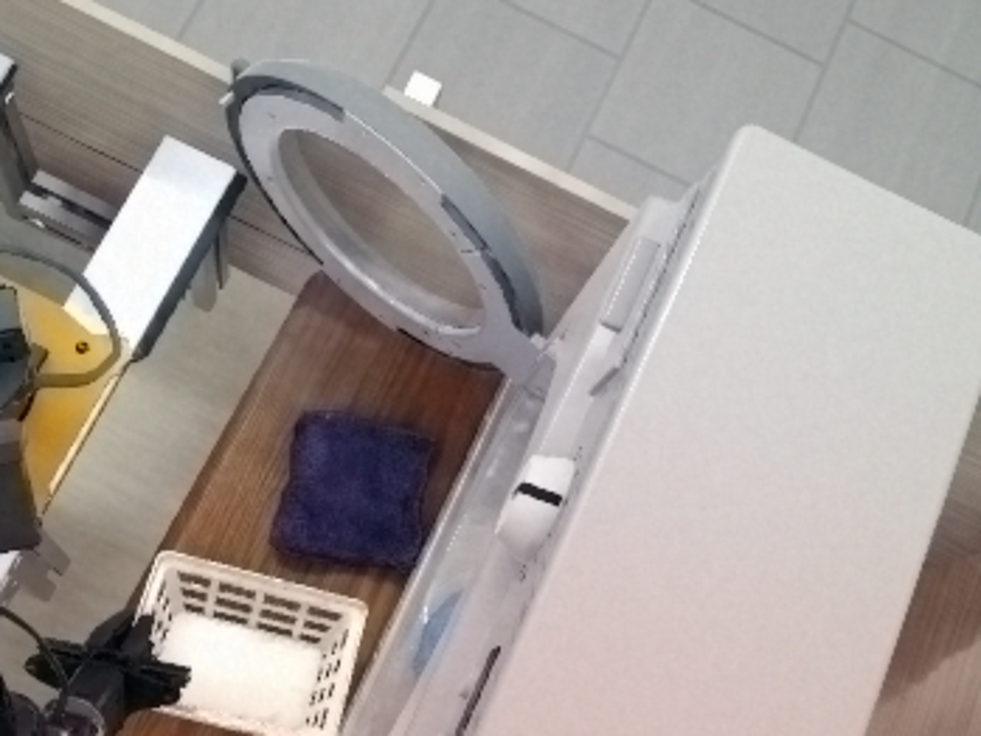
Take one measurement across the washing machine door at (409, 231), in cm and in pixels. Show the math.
Physical size: about 25.9 cm
Opposite edges: (236, 58), (536, 359)
Size in the image = sqrt((536 - 236)^2 + (359 - 58)^2) = 425 px
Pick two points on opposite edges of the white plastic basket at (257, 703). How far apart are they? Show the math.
Physical size: about 10.3 cm
Opposite edges: (223, 726), (261, 576)
Size in the image = sqrt((261 - 223)^2 + (726 - 576)^2) = 155 px
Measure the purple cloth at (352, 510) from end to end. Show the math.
Physical size: about 10.9 cm
Opposite edges: (340, 564), (372, 421)
Size in the image = sqrt((372 - 340)^2 + (564 - 421)^2) = 147 px
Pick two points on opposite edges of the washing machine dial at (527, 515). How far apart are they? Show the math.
Physical size: about 4.6 cm
Opposite edges: (509, 552), (557, 458)
Size in the image = sqrt((557 - 509)^2 + (552 - 458)^2) = 106 px
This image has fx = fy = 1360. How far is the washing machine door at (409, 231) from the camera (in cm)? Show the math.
Distance = focal length * physical size / size in the image = 1360 * 25.9 / 425 = 82.9 cm
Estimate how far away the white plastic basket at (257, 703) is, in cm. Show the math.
Distance = focal length * physical size / size in the image = 1360 * 10.3 / 155 = 90.4 cm
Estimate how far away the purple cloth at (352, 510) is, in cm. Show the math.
Distance = focal length * physical size / size in the image = 1360 * 10.9 / 147 = 100.8 cm
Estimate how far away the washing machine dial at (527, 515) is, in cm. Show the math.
Distance = focal length * physical size / size in the image = 1360 * 4.6 / 106 = 59.0 cm
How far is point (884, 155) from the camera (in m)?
2.18
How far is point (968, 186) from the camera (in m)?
2.19
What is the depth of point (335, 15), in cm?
208.6
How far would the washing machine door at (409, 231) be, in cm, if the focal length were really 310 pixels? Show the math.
Distance = focal length * physical size / size in the image = 310 * 25.9 / 425 = 18.9 cm
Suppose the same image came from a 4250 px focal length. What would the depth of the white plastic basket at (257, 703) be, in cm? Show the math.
Distance = focal length * physical size / size in the image = 4250 * 10.3 / 155 = 282.4 cm
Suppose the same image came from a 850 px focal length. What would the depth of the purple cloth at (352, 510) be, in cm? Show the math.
Distance = focal length * physical size / size in the image = 850 * 10.9 / 147 = 63.0 cm
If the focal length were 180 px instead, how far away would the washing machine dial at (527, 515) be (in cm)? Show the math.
Distance = focal length * physical size / size in the image = 180 * 4.6 / 106 = 7.8 cm
